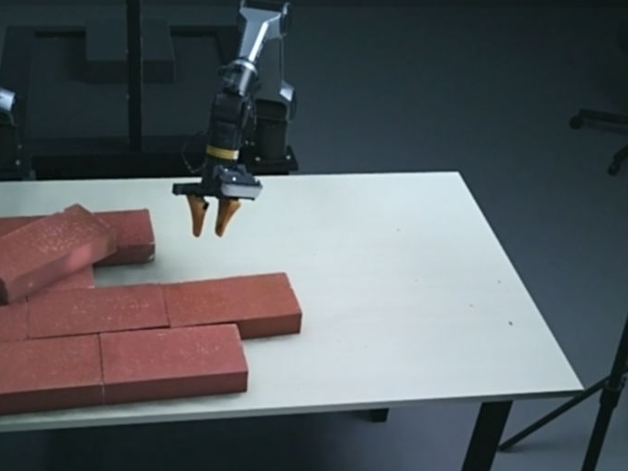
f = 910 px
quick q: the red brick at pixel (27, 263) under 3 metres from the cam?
Yes
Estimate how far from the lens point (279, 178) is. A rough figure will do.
2.1 metres
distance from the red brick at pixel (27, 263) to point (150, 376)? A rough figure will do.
0.3 metres
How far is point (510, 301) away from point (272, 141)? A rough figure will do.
0.6 metres
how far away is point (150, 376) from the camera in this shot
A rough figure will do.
1.5 metres
